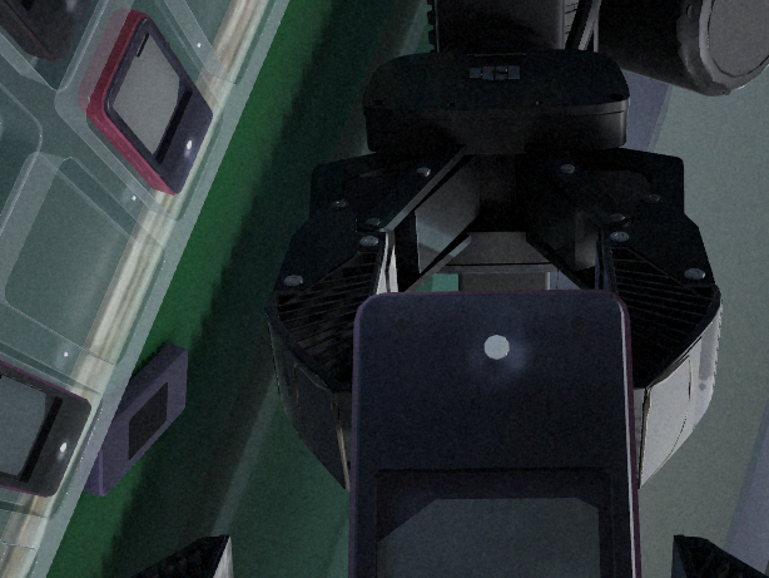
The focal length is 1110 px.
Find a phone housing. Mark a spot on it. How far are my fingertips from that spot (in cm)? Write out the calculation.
Where the fingertips would meet: pixel (485, 562), depth ≈ 19.9 cm
Phone housing: pixel (467, 509), depth ≈ 20.8 cm
Ahead = object depth − fingertip depth = 20.8 − 19.9 = 0.9 cm
Right of the fingertips ≈ -0.3 cm
Down from the fingertips ≈ -0.8 cm
Total distance = √(ahead² + right² + down²) = √(0.9² + (-0.3)² + (-0.8)²) = 1.2 cm
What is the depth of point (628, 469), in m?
0.21
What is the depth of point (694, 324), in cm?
23.5
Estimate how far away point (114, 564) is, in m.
0.79
